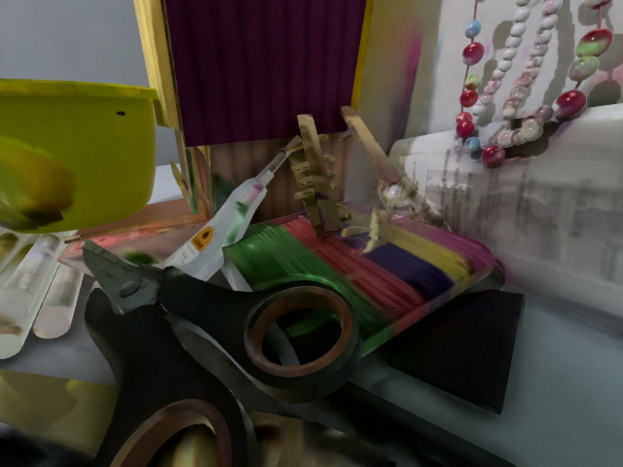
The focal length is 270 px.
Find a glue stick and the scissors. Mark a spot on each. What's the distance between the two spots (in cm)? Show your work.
Glue stick: at (23, 295), depth ≈ 10.4 cm
Scissors: at (155, 362), depth ≈ 6.6 cm
Gap in the image plane ≈ 7.3 cm
Depth gap = 10.4 - 6.6 = 3.8 cm
Total distance = √(gap in the image plane² + depth gap²) = √(7.3² + 3.8²) = 8.2 cm
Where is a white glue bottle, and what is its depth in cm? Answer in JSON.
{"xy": [198, 255], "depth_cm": 12.4}
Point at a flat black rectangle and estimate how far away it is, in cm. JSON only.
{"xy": [479, 324], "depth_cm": 10.1}
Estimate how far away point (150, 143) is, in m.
0.177
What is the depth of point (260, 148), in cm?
14.0
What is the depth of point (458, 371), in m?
0.084
